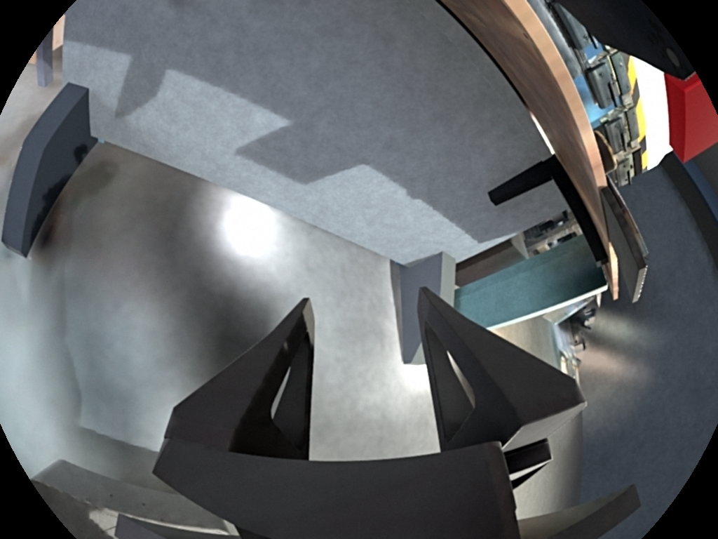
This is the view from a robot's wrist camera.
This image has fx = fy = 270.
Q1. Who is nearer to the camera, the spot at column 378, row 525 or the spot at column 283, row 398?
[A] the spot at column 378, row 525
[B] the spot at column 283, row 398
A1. [A] the spot at column 378, row 525

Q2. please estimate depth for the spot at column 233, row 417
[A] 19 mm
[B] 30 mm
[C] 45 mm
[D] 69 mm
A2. [C] 45 mm

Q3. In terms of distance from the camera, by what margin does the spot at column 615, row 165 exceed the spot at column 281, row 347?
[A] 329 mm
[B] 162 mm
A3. [B] 162 mm

